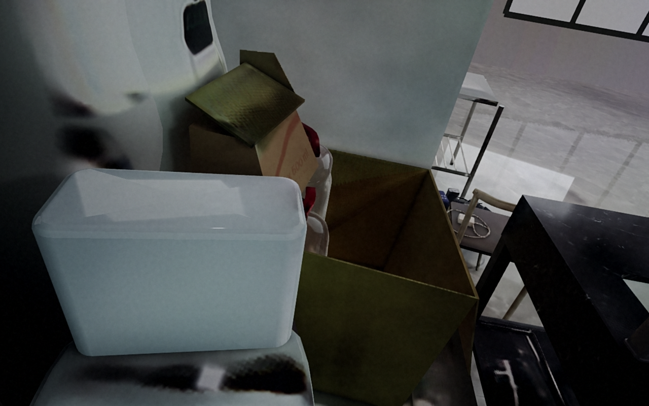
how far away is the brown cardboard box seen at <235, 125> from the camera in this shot about 67.3 centimetres
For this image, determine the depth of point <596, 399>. about 66.7 centimetres
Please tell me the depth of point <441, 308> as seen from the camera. about 82.8 centimetres
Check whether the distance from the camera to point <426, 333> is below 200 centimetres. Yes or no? yes
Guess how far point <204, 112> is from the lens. about 66.1 centimetres
